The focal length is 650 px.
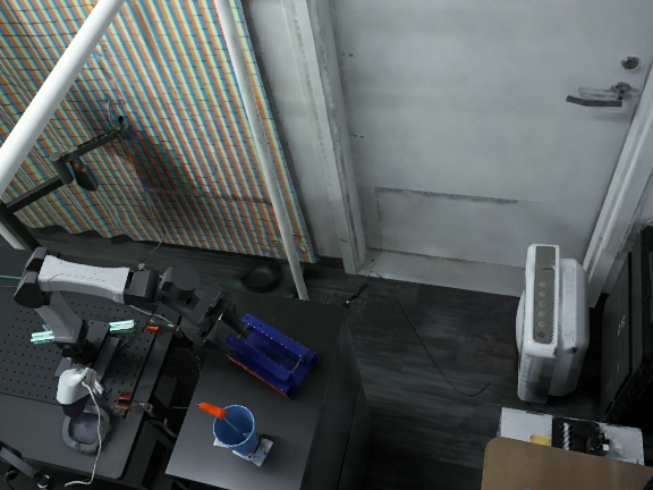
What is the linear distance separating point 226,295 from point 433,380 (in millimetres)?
975

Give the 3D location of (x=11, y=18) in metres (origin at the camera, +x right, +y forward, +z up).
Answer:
(-0.983, 1.968, 0.708)

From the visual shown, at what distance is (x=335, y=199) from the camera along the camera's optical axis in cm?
241.9

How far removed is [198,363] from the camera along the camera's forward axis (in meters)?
1.920

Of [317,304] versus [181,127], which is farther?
[181,127]

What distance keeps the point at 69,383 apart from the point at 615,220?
5.650 feet

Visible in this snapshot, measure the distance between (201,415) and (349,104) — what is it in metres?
1.157

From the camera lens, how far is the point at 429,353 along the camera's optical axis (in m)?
2.593

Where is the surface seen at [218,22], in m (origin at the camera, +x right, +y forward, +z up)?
(-0.303, 1.794, 0.622)

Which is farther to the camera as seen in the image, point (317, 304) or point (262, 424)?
point (317, 304)

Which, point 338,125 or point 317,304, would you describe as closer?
point 317,304

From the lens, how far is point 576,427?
198.7 cm

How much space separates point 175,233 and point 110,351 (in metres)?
1.189

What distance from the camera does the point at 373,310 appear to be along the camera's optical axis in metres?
2.741

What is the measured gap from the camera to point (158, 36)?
1892 millimetres

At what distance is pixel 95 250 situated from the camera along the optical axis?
313.1 centimetres

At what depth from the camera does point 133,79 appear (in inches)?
81.69
